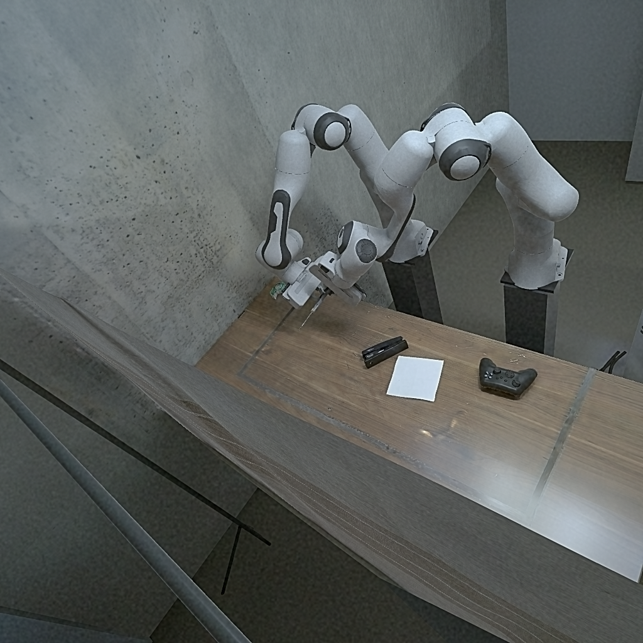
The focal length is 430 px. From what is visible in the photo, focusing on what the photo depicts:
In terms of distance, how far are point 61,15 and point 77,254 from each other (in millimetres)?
620

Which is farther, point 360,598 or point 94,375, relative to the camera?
point 360,598

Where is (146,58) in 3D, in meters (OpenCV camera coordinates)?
(-0.526, -0.792, 1.278)

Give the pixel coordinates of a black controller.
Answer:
[486,370]

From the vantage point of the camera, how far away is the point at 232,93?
1.52 m

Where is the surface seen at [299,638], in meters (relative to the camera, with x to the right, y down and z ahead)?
(-0.091, 1.297, 1.740)

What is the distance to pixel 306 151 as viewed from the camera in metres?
1.28

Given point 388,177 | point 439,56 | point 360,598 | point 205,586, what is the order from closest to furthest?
point 388,177, point 360,598, point 205,586, point 439,56

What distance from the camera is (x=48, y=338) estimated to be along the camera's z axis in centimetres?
128.2

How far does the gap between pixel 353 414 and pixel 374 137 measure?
2.869 feet

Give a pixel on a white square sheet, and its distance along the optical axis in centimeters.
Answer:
(413, 383), 132.5 centimeters

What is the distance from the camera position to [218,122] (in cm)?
151.4

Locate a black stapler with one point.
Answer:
[377,355]

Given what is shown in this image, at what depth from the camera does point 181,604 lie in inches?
78.05

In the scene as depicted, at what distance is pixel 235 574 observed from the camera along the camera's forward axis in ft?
6.52

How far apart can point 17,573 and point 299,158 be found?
63.97 inches

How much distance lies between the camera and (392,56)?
2125 millimetres

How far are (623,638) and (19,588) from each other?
5.833 feet

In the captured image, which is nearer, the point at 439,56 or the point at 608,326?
the point at 608,326

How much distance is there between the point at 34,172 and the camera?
3.762 feet
